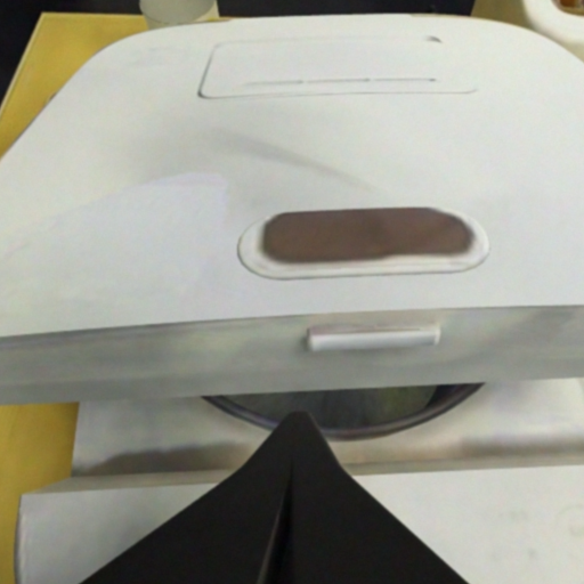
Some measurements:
Give the depth of pixel column 157, row 488 relative to the camera. Use centimeters. Leave out the unit.
16.6
Give the depth of pixel column 237, row 219 relative to the camera. Use centimeters. Leave out the unit.
12.8
Give the depth of pixel column 160, row 390 relative to the camera. Use centimeters. Leave out the unit.
13.6
Give the depth of pixel column 445, row 218 relative to the camera. Use centimeters. Leave out the unit.
12.2
Give the depth of pixel column 94, row 314 relative to the camera. Use centimeters. Leave out the unit.
10.9
Give the depth of pixel column 540, row 354 relative to the camera. Use centimeters. Leave out the unit.
12.3
How far does pixel column 157, row 488 sit from pixel column 160, row 390 in centimeters? Leave out the unit.
5.0
how far is it pixel column 82, row 134 to pixel column 445, row 218
Use centimeters. Leave out the unit.
12.9
